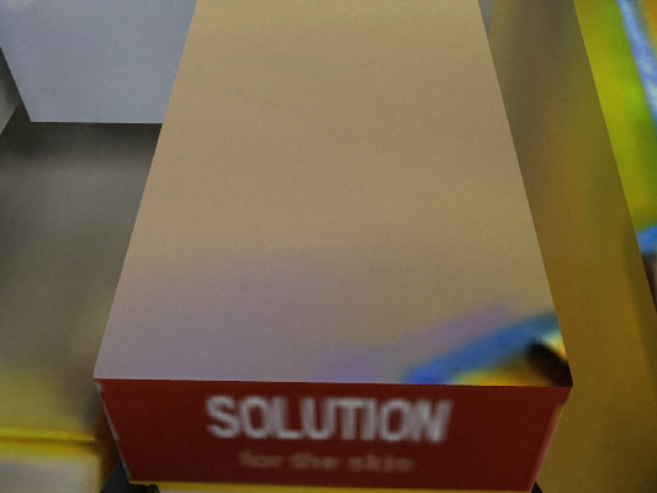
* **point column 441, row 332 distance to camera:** 8.2 cm
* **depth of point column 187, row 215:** 9.5 cm
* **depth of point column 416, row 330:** 8.2 cm
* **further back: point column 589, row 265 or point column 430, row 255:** point column 589, row 265
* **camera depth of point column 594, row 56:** 12.5 cm
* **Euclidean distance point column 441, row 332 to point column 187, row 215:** 3.7 cm
